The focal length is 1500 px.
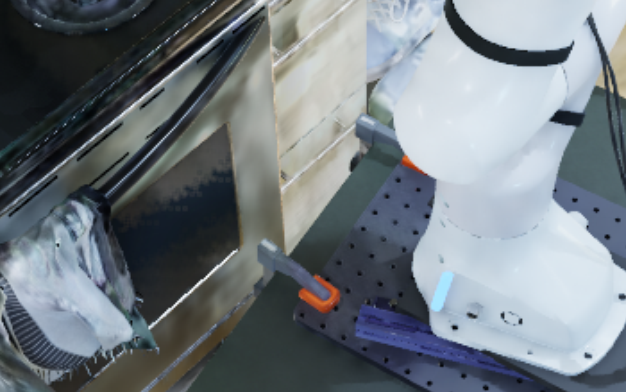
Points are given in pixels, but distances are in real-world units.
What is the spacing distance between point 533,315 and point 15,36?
646 mm

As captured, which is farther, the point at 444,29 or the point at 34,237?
the point at 34,237

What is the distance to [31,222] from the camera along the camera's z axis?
64.18 inches

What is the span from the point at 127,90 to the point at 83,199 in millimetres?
132

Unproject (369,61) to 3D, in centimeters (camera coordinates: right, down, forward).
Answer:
(8.6, -20.6, 231.9)

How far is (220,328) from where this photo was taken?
218.9 centimetres

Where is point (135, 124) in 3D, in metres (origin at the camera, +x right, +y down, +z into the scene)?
(-0.200, -0.080, 1.676)

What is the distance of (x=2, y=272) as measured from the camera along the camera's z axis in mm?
1552

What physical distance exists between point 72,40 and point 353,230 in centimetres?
37.5

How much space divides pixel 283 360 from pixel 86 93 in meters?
0.354

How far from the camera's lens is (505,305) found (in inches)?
58.70

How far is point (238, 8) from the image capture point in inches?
68.05

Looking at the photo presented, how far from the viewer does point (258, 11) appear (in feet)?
5.707

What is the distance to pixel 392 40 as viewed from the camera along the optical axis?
7.634 feet

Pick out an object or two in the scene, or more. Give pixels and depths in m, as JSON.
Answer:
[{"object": "grey towel", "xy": [79, 303], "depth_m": 1.619}]

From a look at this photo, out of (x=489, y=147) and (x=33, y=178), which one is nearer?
(x=489, y=147)

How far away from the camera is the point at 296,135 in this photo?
2.201 metres

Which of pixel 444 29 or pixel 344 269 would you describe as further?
pixel 344 269
